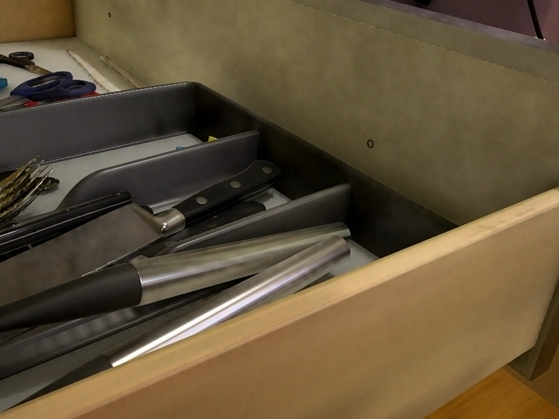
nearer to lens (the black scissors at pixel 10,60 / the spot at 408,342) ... The spot at 408,342
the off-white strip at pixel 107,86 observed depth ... 67.4 cm
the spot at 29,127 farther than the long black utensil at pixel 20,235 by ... 12.0 cm
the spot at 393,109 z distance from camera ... 39.0 cm
